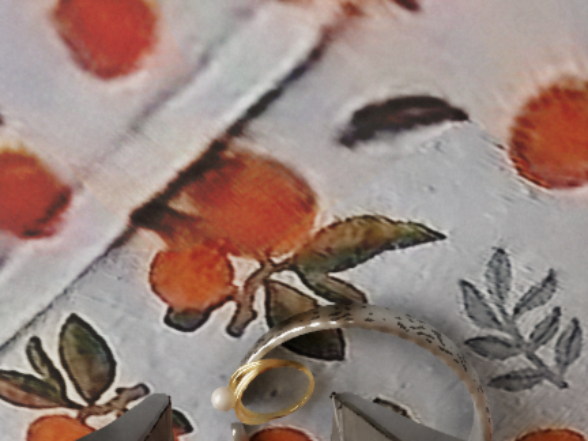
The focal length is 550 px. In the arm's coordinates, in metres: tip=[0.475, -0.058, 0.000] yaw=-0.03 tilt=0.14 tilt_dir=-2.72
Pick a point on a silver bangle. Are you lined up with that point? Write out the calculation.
Silver bangle: pixel (262, 346)
Where the gripper would land: (256, 378)
Offset right in the picture ≈ 0.002 m
Offset up in the picture ≈ 0.013 m
Picture right, in the arm's axes = (cos(yaw), sin(yaw)) = (cos(-0.03), sin(-0.03)) = (1.000, -0.030)
Picture up, in the arm's axes = (-sin(yaw), cos(yaw)) = (0.030, 1.000)
Move = offset right × picture right + offset up × picture up = 0.002 × (1.000, -0.030) + 0.013 × (0.030, 1.000) = (0.002, 0.013) m
Goal = tip + move = (0.475, -0.058) + (0.002, 0.013) = (0.477, -0.045) m
Length of the move = √(0.002² + 0.013²) = 0.013 m
Lined up (within 0.02 m)? 0.013 < 0.02, so yes
